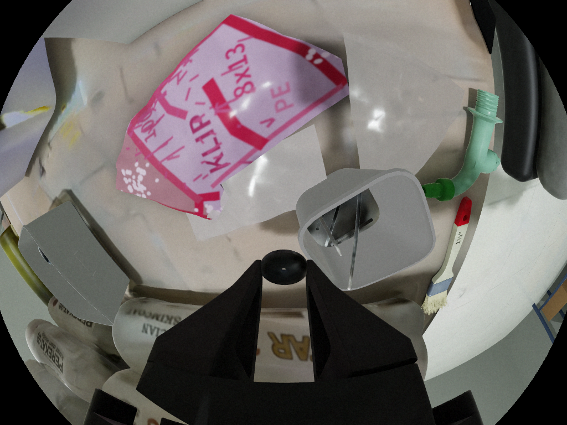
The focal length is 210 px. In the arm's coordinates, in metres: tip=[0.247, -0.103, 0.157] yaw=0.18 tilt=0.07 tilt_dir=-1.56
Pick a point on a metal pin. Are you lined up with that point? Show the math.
Metal pin: at (355, 246)
Going straight down, the gripper lands at: (285, 211)
Offset right in the picture ≈ 0.054 m
Offset up in the picture ≈ -0.013 m
Picture right, in the arm's axes = (cos(yaw), sin(yaw)) = (cos(0.18), sin(0.18)) = (0.984, 0.179)
Picture up, in the arm's axes = (-sin(yaw), cos(yaw)) = (-0.179, 0.984)
Move = offset right · picture right + offset up · picture up = 0.054 · (0.984, 0.179) + (-0.013) · (-0.179, 0.984) = (0.055, -0.003) m
New position = tip + move = (0.247, -0.103) + (0.055, -0.003) = (0.302, -0.106) m
Distance to move = √(0.055² + (-0.003)²) = 0.055 m
Lined up (within 0.02 m)? 0.055 ≥ 0.02, so no
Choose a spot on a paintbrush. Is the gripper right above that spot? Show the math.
Paintbrush: at (439, 283)
Going straight down, the gripper lands at: (285, 211)
Offset right in the picture ≈ 0.207 m
Offset up in the picture ≈ -0.106 m
Picture right, in the arm's axes = (cos(yaw), sin(yaw)) = (cos(0.18), sin(0.18)) = (0.984, 0.179)
Picture up, in the arm's axes = (-sin(yaw), cos(yaw)) = (-0.179, 0.984)
Move = offset right · picture right + offset up · picture up = 0.207 · (0.984, 0.179) + (-0.106) · (-0.179, 0.984) = (0.223, -0.067) m
New position = tip + move = (0.247, -0.103) + (0.223, -0.067) = (0.470, -0.170) m
Distance to move = √(0.223² + (-0.067)²) = 0.233 m
Lined up (within 0.02 m)? 0.233 ≥ 0.02, so no
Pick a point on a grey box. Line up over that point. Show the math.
Grey box: at (79, 275)
Going straight down, the gripper lands at: (285, 211)
Offset right in the picture ≈ -0.252 m
Offset up in the picture ≈ -0.057 m
Picture right, in the arm's axes = (cos(yaw), sin(yaw)) = (cos(0.18), sin(0.18)) = (0.984, 0.179)
Picture up, in the arm's axes = (-sin(yaw), cos(yaw)) = (-0.179, 0.984)
Move = offset right · picture right + offset up · picture up = -0.252 · (0.984, 0.179) + (-0.057) · (-0.179, 0.984) = (-0.238, -0.101) m
New position = tip + move = (0.247, -0.103) + (-0.238, -0.101) = (0.009, -0.204) m
Distance to move = √((-0.238)² + (-0.101)²) = 0.259 m
Lined up before moving (within 0.02 m)? 0.259 ≥ 0.02, so no
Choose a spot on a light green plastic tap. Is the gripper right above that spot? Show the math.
Light green plastic tap: at (462, 182)
Going straight down, the gripper lands at: (285, 211)
Offset right in the picture ≈ 0.155 m
Offset up in the picture ≈ 0.039 m
Picture right, in the arm's axes = (cos(yaw), sin(yaw)) = (cos(0.18), sin(0.18)) = (0.984, 0.179)
Picture up, in the arm's axes = (-sin(yaw), cos(yaw)) = (-0.179, 0.984)
Move = offset right · picture right + offset up · picture up = 0.155 · (0.984, 0.179) + 0.039 · (-0.179, 0.984) = (0.146, 0.066) m
New position = tip + move = (0.247, -0.103) + (0.146, 0.066) = (0.393, -0.037) m
Distance to move = √(0.146² + 0.066²) = 0.160 m
Lined up (within 0.02 m)? 0.160 ≥ 0.02, so no
